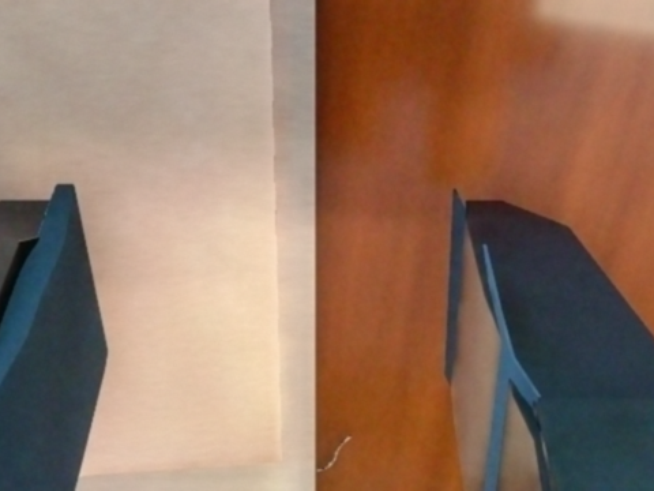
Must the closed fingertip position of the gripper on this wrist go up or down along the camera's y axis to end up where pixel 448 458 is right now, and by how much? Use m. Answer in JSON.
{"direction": "down", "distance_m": 0.032}

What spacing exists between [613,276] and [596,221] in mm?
10

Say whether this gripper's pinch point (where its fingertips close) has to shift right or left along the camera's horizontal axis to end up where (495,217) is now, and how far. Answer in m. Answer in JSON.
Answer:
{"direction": "right", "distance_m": 0.024}

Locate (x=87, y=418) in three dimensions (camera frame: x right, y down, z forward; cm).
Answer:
(-2.7, 1.9, 10.8)

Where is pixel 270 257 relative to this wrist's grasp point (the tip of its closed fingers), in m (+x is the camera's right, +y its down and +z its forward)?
(-0.002, -0.002, 0.022)

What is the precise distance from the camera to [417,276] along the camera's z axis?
0.460ft

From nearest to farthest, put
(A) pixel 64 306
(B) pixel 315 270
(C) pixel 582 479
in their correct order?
(C) pixel 582 479
(A) pixel 64 306
(B) pixel 315 270

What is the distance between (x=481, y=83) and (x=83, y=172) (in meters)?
0.05

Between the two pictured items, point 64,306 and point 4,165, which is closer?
point 64,306

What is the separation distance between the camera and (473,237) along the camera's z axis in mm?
97

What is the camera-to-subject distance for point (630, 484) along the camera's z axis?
0.07 m

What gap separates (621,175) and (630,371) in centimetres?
5.8

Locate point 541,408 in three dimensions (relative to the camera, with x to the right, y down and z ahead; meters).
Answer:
(0.016, 0.012, 0.073)

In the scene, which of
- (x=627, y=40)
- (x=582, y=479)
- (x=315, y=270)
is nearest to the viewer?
(x=582, y=479)

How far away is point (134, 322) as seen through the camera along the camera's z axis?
141 millimetres

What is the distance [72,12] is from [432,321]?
0.220 ft

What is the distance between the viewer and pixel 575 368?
0.08m

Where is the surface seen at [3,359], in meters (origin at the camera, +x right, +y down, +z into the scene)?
(-0.028, 0.010, 0.084)

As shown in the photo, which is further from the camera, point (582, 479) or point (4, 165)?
point (4, 165)

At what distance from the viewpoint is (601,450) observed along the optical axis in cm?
6.9

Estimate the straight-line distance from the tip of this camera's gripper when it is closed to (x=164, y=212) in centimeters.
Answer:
2.6

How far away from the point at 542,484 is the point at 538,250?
0.105 ft

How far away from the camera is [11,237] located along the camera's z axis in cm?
9.8

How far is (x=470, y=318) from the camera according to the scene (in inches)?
3.83

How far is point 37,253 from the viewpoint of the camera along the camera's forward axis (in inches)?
3.84

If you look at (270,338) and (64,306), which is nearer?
(64,306)

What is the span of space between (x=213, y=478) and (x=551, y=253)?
3.42 inches
